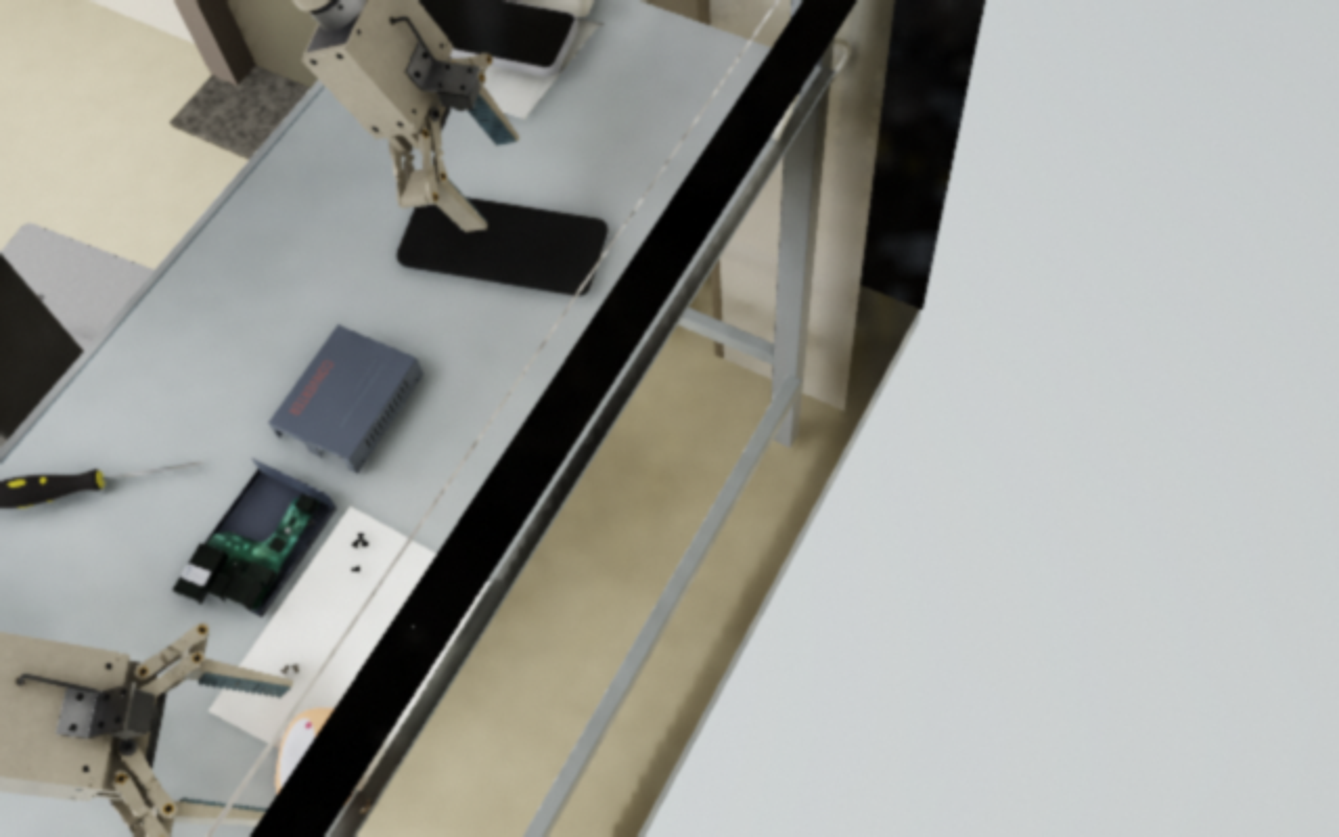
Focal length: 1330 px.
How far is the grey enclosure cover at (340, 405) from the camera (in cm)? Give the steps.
Physical size ≈ 9.9 cm
Endpoints: (310, 451), (382, 343)
Size in the image = √((382 - 310)² + (451 - 343)²) = 130 px
Distance from the camera = focal length × physical size / size in the image = 1330 × 9.9 / 130 = 101.3 cm
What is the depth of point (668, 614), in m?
1.493
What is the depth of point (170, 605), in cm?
95.2
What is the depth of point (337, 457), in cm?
100.2
